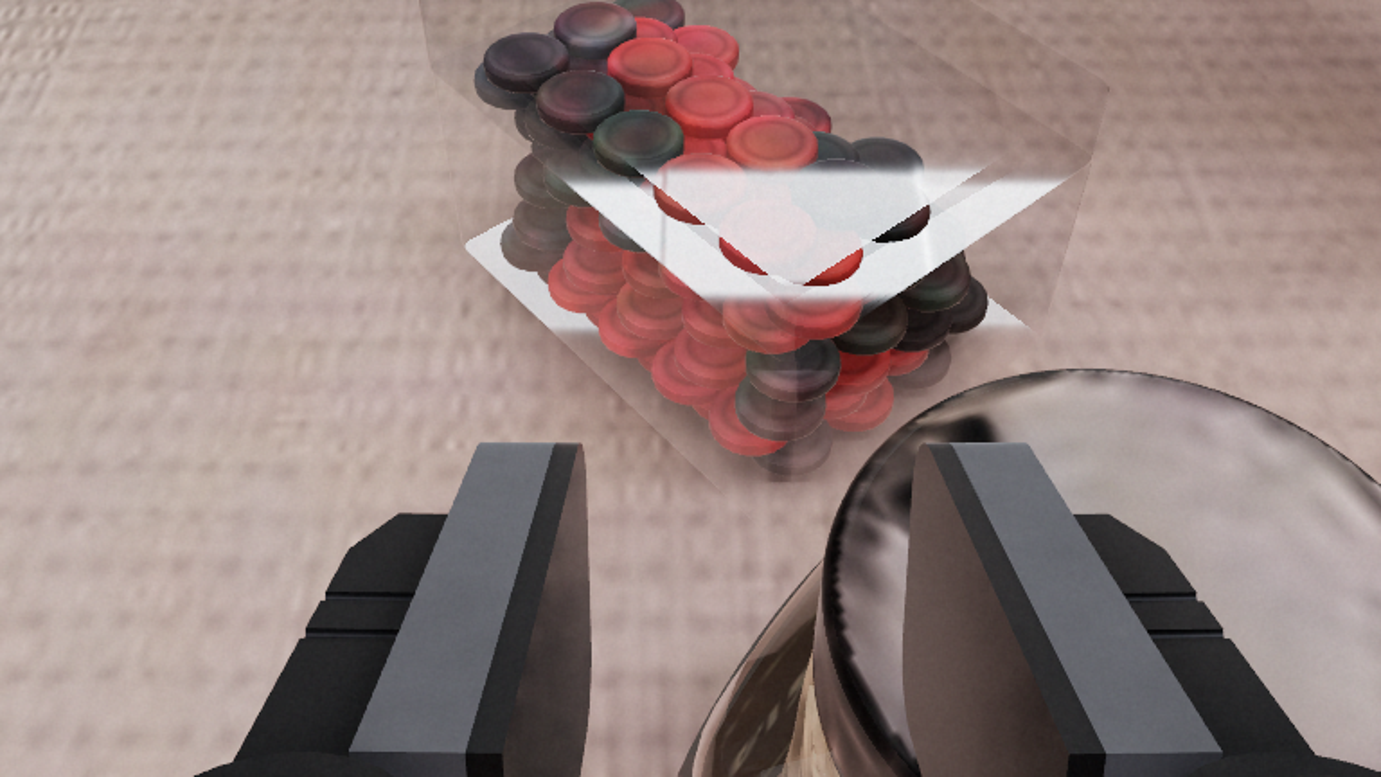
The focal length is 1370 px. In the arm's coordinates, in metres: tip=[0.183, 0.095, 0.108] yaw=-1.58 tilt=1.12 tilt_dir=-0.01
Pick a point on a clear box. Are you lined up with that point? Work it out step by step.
Clear box: at (741, 428)
Spot straight below the gripper: below the picture
Gap right in the picture ≈ 0.005 m
Gap up in the picture ≈ 0.112 m
Picture right, in the arm's axes = (cos(yaw), sin(yaw)) = (cos(-1.58), sin(-1.58)) = (-0.009, -1.000)
Picture up, in the arm's axes = (-sin(yaw), cos(yaw)) = (1.000, -0.009)
Move = gap right * picture right + gap up * picture up = 0.005 * (-0.009, -1.000) + 0.112 * (1.000, -0.009) = (0.112, -0.006) m
New position = tip + move = (0.183, 0.095) + (0.112, -0.006) = (0.295, 0.089) m
Distance to move = sqrt(0.112^2 + (-0.006)^2) = 0.112 m
Lined up (within 0.02 m)? 0.112 >= 0.02, so no
